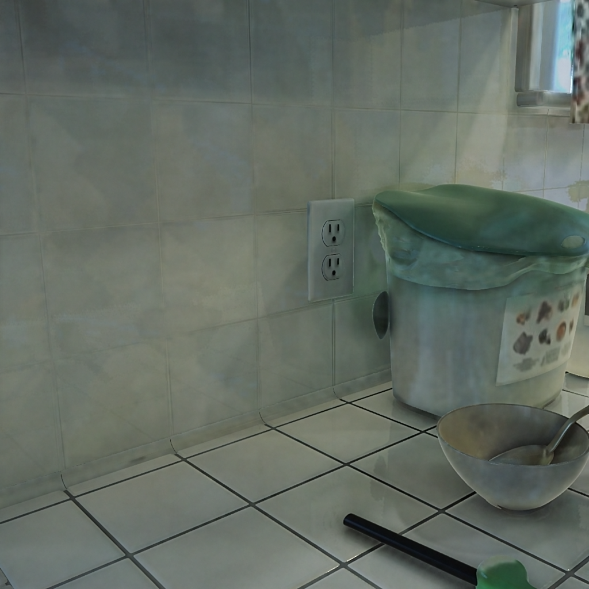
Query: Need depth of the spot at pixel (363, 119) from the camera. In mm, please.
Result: 774
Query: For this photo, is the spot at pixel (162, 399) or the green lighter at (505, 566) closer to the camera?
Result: green lighter at (505, 566)
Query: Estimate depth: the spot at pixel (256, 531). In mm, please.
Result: 524
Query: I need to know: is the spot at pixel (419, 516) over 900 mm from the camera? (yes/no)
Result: No.
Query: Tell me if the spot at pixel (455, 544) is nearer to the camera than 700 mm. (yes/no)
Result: Yes.
